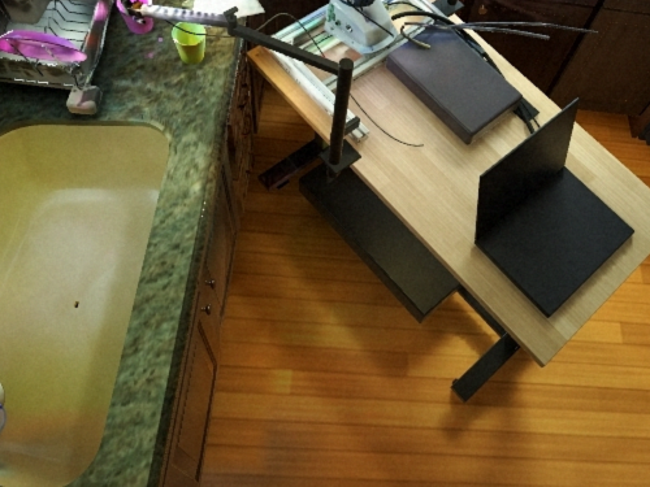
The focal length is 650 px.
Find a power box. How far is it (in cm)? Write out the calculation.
Position in the image: (436, 75)
Edge pixels: (414, 42), (497, 123)
Size in pixels = √((497 − 414)² + (123 − 42)²) = 116 px
Physical size ≈ 33.6 cm
Depth = focal length × physical size ÷ size in pixels = 650 × 33.6 ÷ 116 = 188.3 cm
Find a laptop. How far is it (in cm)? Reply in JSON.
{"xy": [538, 218], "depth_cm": 170.8}
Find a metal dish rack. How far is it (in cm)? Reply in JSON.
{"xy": [43, 72], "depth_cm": 149.7}
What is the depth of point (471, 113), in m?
1.79
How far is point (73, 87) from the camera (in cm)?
154.1
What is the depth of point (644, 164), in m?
2.89
